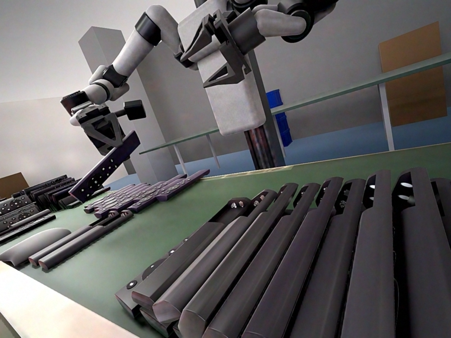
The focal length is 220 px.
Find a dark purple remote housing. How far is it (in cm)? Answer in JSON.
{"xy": [90, 186], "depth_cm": 41.0}
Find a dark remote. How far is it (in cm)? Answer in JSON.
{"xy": [298, 263], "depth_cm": 12.4}
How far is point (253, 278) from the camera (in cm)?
13.2
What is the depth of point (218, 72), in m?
0.450
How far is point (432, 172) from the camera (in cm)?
26.9
